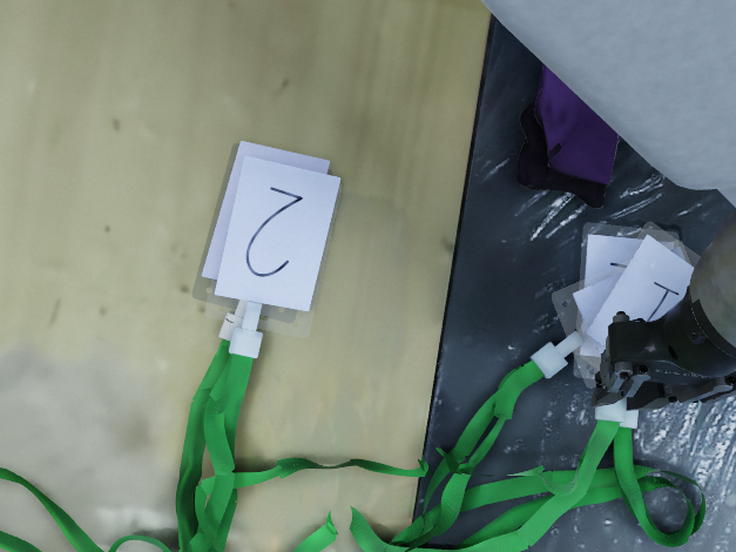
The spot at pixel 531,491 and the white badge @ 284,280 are 24.0 cm apart.
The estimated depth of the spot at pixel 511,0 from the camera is 26.0 cm.
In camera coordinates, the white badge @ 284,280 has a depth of 63.4 cm.
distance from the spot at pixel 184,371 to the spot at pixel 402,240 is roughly 18.6 cm
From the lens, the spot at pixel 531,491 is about 64.5 cm away.
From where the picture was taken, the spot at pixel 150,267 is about 63.0 cm away.
